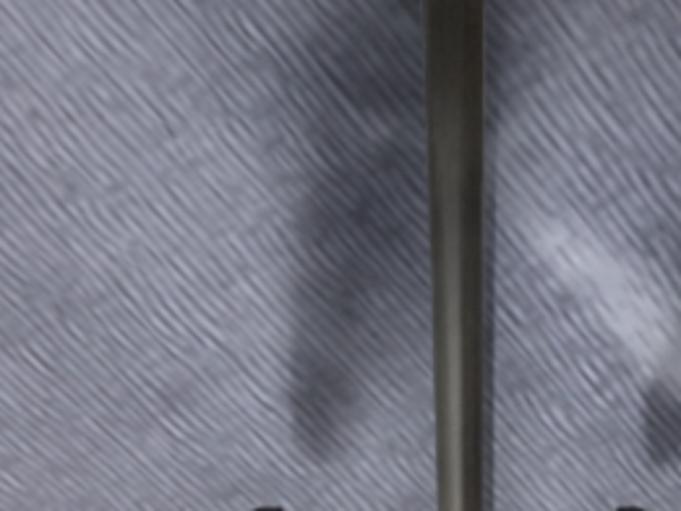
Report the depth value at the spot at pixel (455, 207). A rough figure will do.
7 inches.

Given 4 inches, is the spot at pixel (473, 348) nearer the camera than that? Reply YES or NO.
NO.

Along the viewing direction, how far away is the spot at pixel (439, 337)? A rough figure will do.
7 inches.

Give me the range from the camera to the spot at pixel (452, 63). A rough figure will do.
6 inches.

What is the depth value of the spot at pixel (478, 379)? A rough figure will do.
7 inches.

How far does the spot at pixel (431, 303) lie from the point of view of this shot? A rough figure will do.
7 inches.

